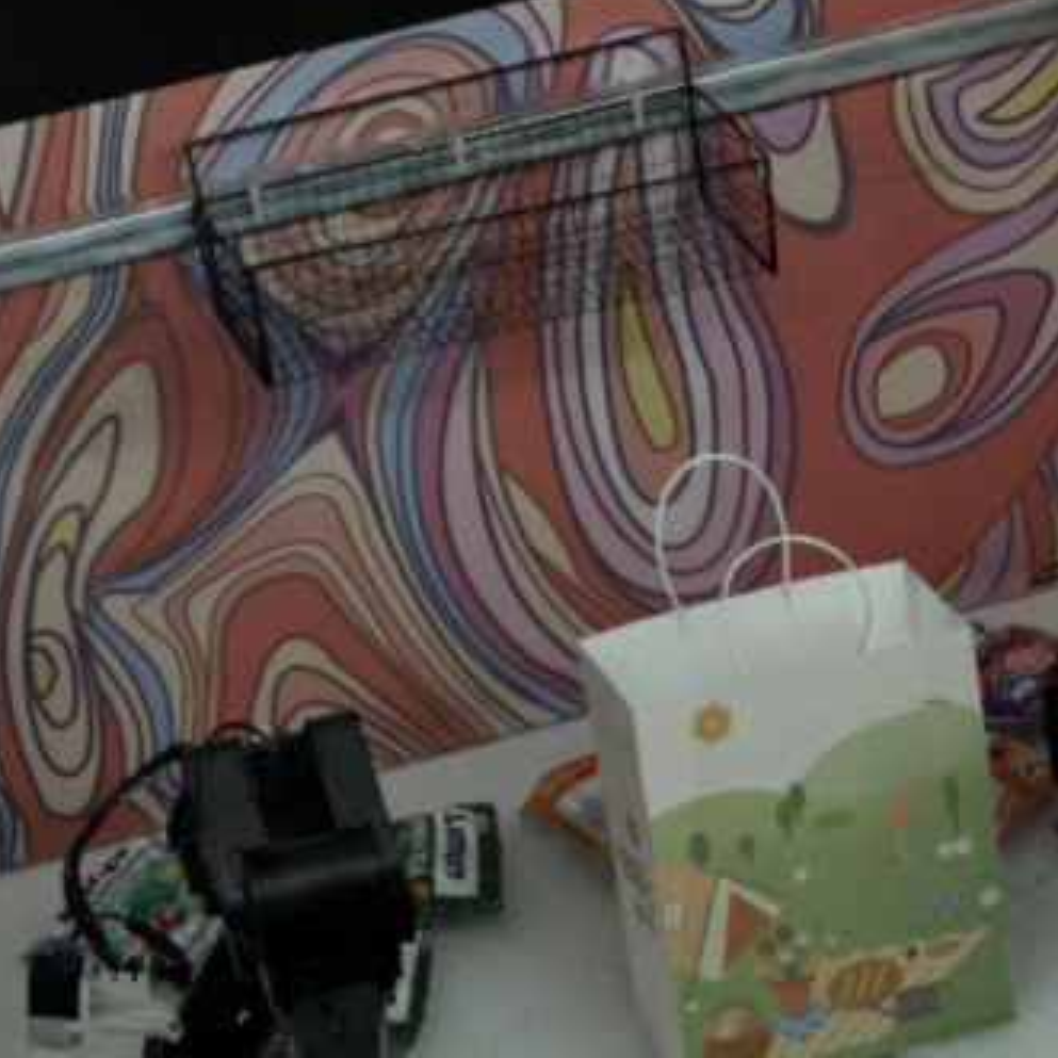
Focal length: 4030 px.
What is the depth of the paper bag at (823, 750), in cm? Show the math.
Actual span: about 23.3 cm
Edges: (601, 782), (983, 728)
Span in pixels = sqrt((983 - 601)^2 + (782 - 728)^2) = 386 px
Depth = focal length * actual span / span in pixels = 4030 * 23.3 / 386 = 243.3 cm
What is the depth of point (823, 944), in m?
2.42
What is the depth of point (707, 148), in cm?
276.6
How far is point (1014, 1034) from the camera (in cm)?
245.9
